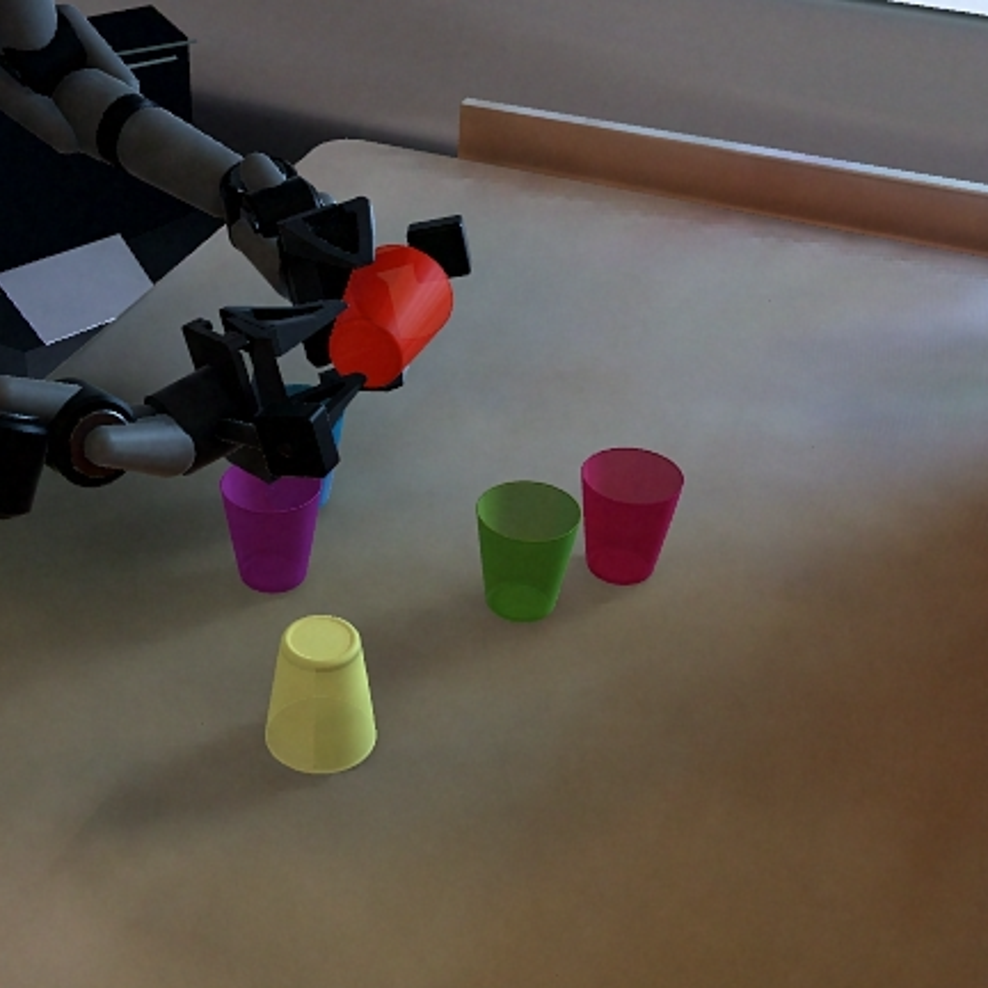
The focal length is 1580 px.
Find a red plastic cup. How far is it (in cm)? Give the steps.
Pixel: (405, 293)
Opposite edges: (335, 367), (432, 260)
Span in pixels = √((432 − 335)² + (367 − 260)²) = 144 px
True span ≈ 10.4 cm
Depth = focal length × true span / span in pixels = 1580 × 10.4 / 144 = 114.1 cm
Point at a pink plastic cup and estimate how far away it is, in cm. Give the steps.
Pixel: (648, 492)
Opposite edges: (632, 448), (632, 584)
Span in pixels = 584 − 448 = 136 px
True span ≈ 10.6 cm
Depth = focal length × true span / span in pixels = 1580 × 10.6 / 136 = 123.1 cm
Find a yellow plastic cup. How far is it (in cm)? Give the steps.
Pixel: (325, 673)
Opposite edges: (320, 615), (320, 772)
Span in pixels = 772 − 615 = 157 px
True span ≈ 10.5 cm
Depth = focal length × true span / span in pixels = 1580 × 10.5 / 157 = 105.7 cm
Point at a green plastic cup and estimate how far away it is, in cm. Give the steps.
Pixel: (513, 518)
Opposite edges: (528, 480), (528, 621)
Span in pixels = 621 − 480 = 141 px
True span ≈ 10.6 cm
Depth = focal length × true span / span in pixels = 1580 × 10.6 / 141 = 118.8 cm
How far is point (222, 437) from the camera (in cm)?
98.5
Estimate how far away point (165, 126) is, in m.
1.322
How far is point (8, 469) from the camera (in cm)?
91.8
